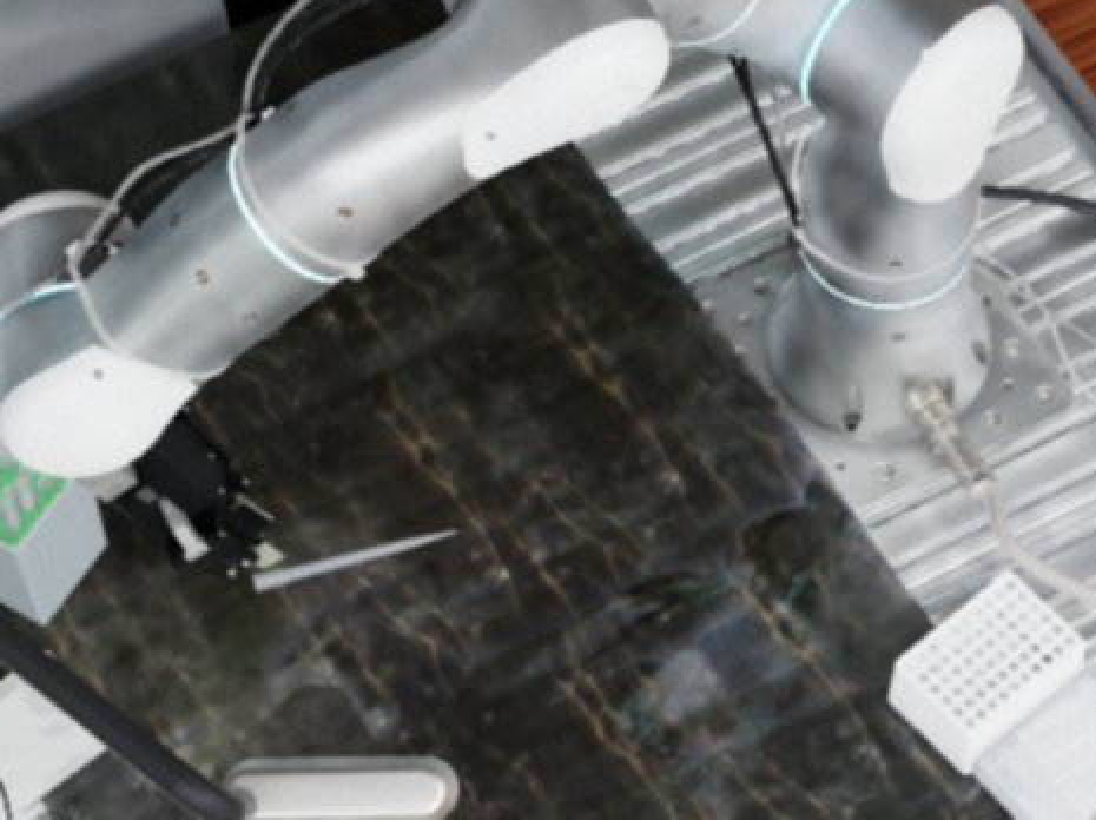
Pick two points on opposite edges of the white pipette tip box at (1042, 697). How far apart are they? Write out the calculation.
Physical size ≈ 11.6 cm
Opposite edges: (965, 774), (1084, 656)
Apparent size = √((1084 − 965)² + (774 − 656)²) = 168 px
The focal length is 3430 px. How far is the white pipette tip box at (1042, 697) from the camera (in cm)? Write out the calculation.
Distance from the camera = focal length × physical size / apparent size = 3430 × 11.6 / 168 = 236.8 cm
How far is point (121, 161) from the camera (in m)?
2.69
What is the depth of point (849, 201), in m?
2.28
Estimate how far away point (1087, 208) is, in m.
2.61
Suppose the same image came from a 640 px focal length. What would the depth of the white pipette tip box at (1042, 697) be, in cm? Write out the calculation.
Distance from the camera = focal length × physical size / apparent size = 640 × 11.6 / 168 = 44.2 cm
